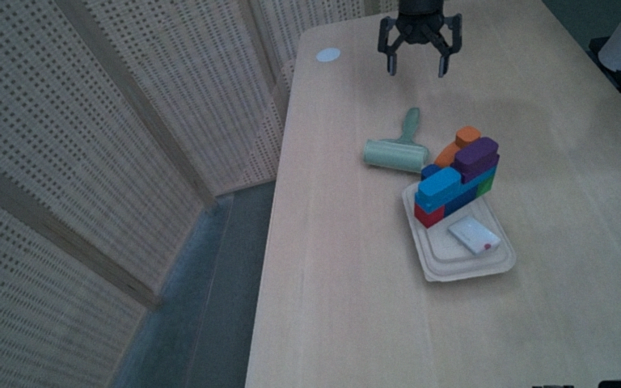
The scene depth at the green lint roller seen at (391,155) is 67 cm.
The image puts pixel (418,69) at a depth of 89 cm.
The distance between the lens and the colourful toy block tower seen at (455,181) is 49 cm.
Taking depth into account, pixel (166,169) and the colourful toy block tower seen at (455,181) are 124 cm apart.
The distance from the camera to pixel (166,169) is 144 cm.
Relative to the camera, pixel (610,120) is deeper than pixel (366,326) by 14 cm.
The camera sees pixel (469,262) at a depth of 50 cm.
